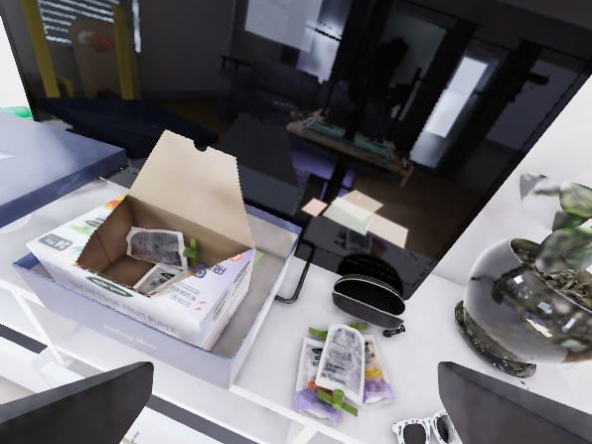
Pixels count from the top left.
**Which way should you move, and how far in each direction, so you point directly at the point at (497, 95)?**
right by 259 millimeters, up by 242 millimeters

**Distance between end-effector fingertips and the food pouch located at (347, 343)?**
about 400 millimeters

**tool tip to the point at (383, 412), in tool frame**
right by 115 millimeters, down by 239 millimeters, forward by 343 millimeters

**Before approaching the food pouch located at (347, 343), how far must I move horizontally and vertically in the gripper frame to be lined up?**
right by 59 millimeters, down by 143 millimeters

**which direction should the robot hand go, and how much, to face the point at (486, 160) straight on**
right by 273 millimeters, up by 166 millimeters

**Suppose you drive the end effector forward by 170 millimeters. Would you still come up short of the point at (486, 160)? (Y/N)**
Y

